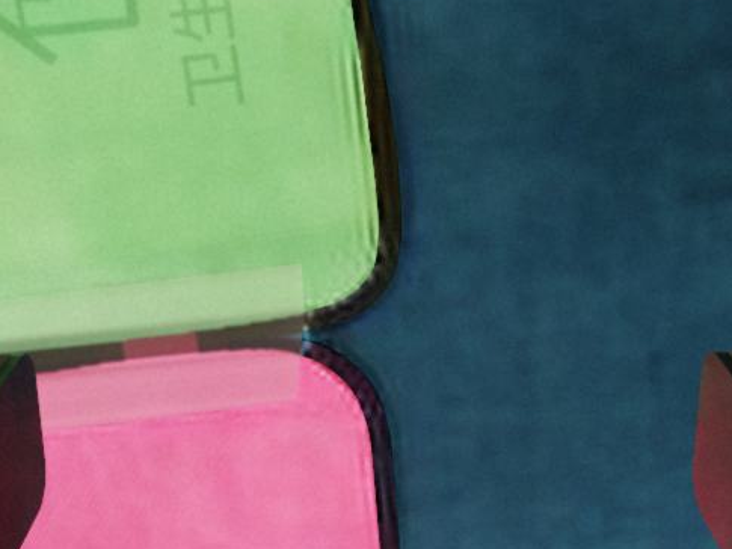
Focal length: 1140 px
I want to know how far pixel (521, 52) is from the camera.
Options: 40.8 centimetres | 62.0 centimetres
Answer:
40.8 centimetres
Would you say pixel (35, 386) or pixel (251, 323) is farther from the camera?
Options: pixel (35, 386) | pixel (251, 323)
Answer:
pixel (251, 323)
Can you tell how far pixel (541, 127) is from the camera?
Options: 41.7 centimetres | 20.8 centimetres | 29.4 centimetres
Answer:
41.7 centimetres
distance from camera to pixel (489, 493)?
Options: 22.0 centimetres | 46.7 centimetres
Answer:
46.7 centimetres
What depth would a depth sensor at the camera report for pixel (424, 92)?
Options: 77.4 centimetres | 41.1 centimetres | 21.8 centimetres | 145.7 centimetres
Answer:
41.1 centimetres
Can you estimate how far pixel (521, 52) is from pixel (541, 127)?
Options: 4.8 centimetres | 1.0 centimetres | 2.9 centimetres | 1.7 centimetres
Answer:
2.9 centimetres
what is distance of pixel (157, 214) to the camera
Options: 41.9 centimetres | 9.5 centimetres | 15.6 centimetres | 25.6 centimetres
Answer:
41.9 centimetres
